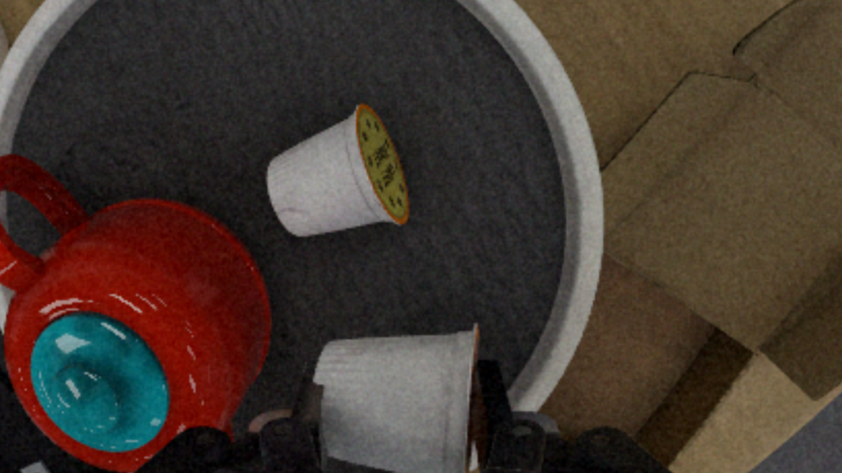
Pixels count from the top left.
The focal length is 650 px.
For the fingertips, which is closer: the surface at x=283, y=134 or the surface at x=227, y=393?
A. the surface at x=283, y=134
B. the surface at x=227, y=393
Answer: B.
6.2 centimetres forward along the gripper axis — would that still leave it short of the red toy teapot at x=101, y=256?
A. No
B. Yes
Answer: A.
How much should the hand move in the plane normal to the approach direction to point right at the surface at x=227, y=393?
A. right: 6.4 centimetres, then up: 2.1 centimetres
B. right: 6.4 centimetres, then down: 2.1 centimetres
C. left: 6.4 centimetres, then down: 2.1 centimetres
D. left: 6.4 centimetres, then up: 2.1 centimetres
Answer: C.
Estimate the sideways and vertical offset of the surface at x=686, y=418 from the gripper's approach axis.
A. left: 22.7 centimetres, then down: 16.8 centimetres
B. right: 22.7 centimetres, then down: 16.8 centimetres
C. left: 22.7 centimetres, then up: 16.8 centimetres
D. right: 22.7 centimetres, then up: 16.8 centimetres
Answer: B.
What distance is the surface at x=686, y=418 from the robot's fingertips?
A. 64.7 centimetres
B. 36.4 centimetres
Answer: B.
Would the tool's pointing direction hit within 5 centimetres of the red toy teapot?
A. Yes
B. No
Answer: B.
